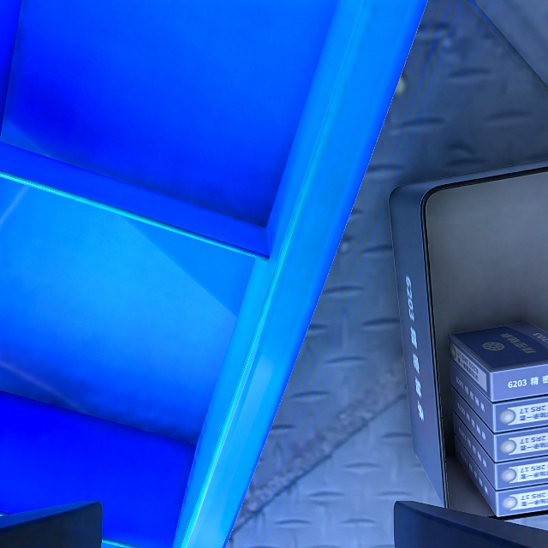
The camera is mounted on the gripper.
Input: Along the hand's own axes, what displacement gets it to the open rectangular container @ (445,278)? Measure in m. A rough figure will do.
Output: 0.10 meters to the right, 0.06 meters up and 0.13 meters forward from the fingertips.
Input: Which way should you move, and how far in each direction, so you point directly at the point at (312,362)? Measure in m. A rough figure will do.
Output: Translate 0.03 meters to the right and 0.01 meters up.
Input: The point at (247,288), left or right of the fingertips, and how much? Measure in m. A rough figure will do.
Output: Around 0.01 meters to the left.
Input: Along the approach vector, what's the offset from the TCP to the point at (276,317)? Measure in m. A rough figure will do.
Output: 0.03 meters forward.
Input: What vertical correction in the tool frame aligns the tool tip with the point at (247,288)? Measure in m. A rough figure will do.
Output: In the gripper frame, the vertical correction needed to align with the point at (247,288) is 0.05 meters up.
